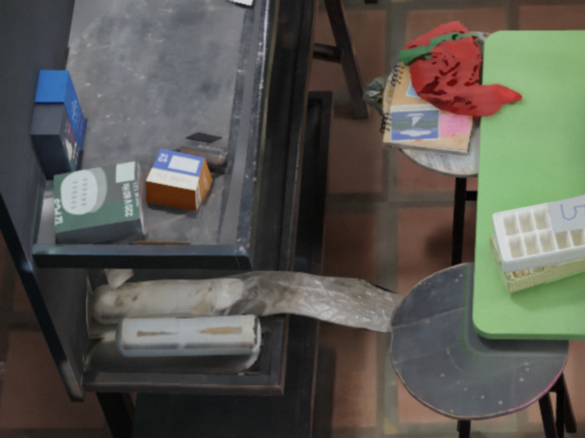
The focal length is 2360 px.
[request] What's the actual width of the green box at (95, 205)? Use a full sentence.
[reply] To fit around the green box at (95, 205), the fingers should spread 0.15 m.
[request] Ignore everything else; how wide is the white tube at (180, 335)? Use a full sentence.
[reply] The white tube at (180, 335) measures 0.07 m across.
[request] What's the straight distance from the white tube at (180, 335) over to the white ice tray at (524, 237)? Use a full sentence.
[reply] The actual distance between the white tube at (180, 335) and the white ice tray at (524, 237) is close to 0.63 m.
